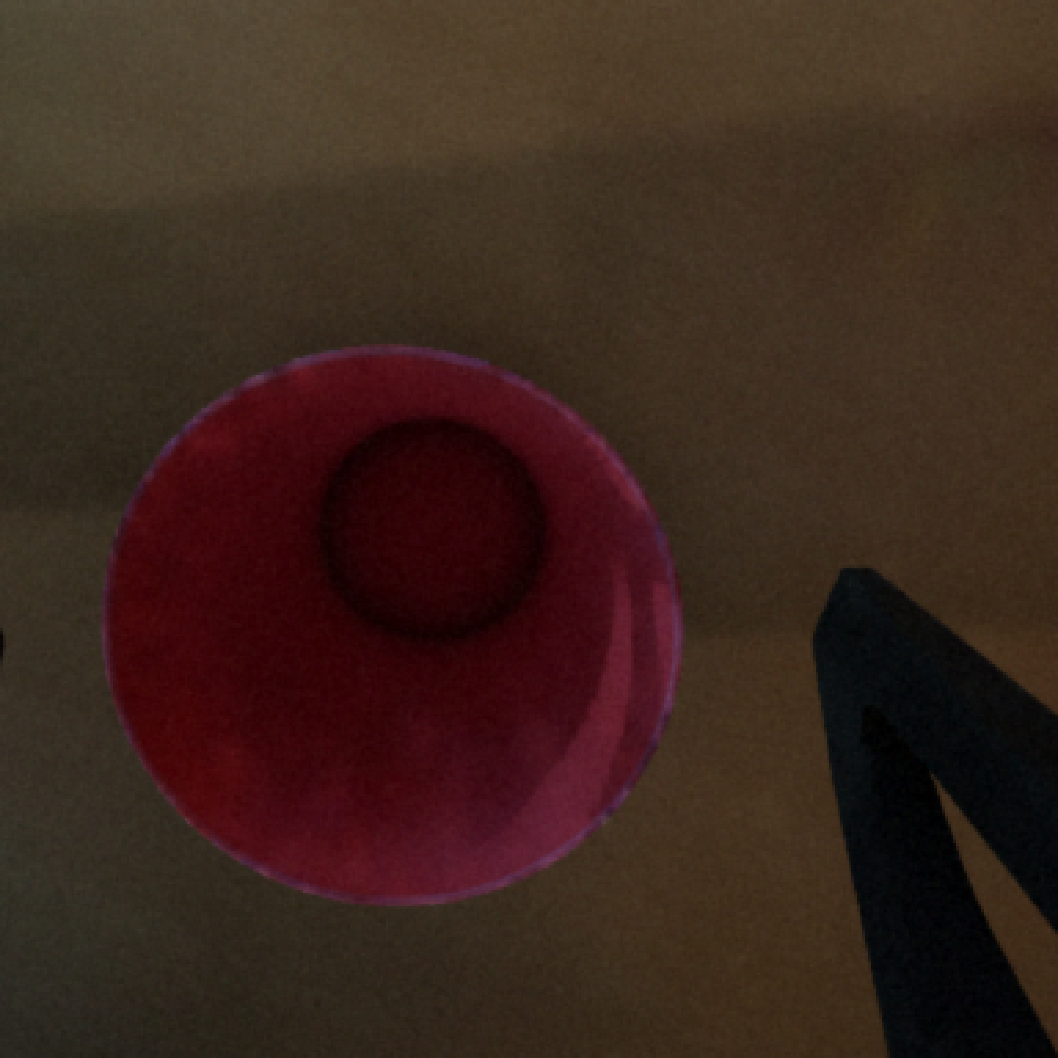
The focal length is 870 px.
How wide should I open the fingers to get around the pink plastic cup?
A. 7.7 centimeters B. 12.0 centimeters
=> A.
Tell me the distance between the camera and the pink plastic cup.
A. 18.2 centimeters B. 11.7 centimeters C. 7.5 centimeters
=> A.
